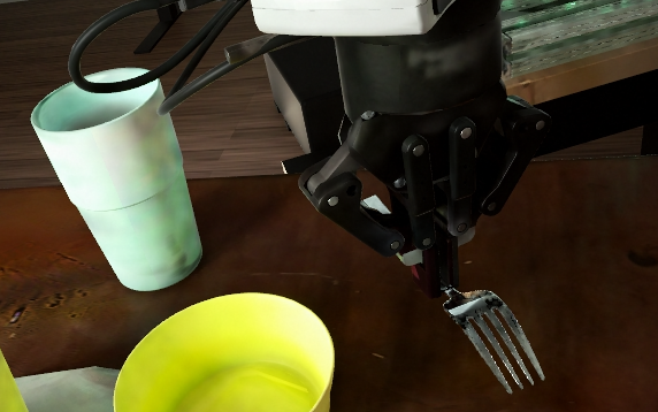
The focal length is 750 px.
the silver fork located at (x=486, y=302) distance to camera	0.387 metres
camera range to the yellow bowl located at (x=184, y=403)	0.442 metres
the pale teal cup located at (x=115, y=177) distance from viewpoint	0.472 metres
